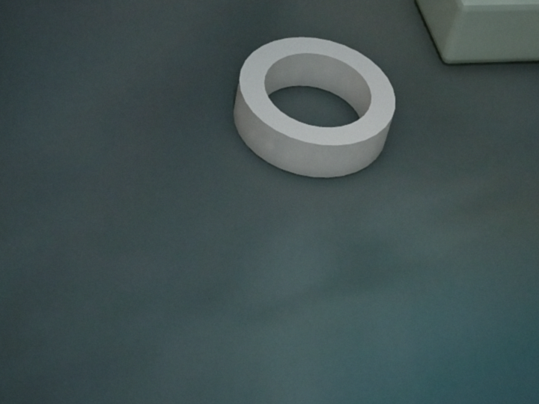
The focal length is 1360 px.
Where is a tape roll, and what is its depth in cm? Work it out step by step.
Pixel: (296, 66)
Edges: (236, 93), (391, 121)
Size in the image = sqrt((391 - 236)^2 + (121 - 93)^2) = 158 px
True size: about 6.3 cm
Depth = focal length * true size / size in the image = 1360 * 6.3 / 158 = 54.2 cm
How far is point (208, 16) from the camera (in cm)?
59.5
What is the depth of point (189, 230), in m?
0.51
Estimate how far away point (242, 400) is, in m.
0.47
